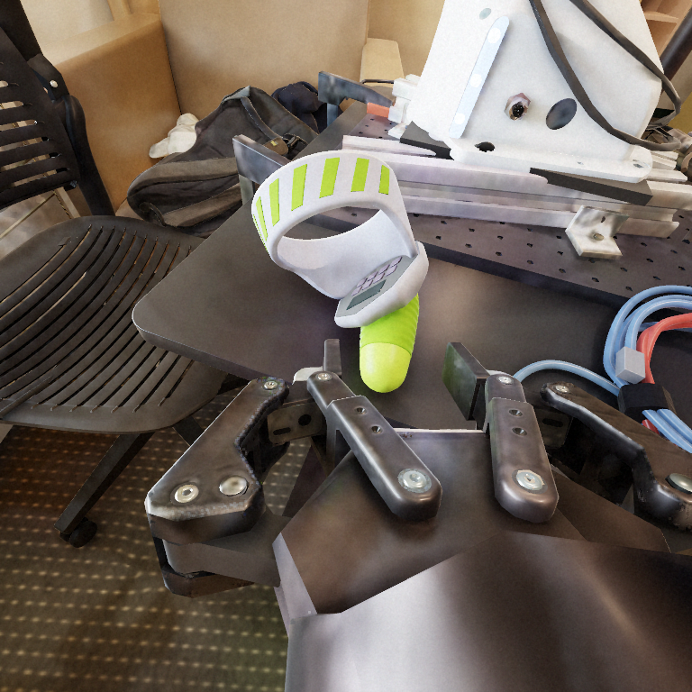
Question: Looking at this frame, how far are the fingertips from the handheld gadget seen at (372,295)?
Answer: 3.9 cm

Question: Do we move right or left to line up with pixel (676,99)?
Answer: right

Question: Pixel (468,59) within 41 cm of the fingers' ends? (yes/no)
Answer: yes

Question: How far must I translate sideways so my jaws align with pixel (670,275)?
Answer: right: 25.2 cm

Question: Pixel (670,275) — depth?
Answer: 28.0 cm

Question: How far ahead of your fingertips is pixel (676,99), counting only the way the gripper faces?
Answer: 15.2 cm

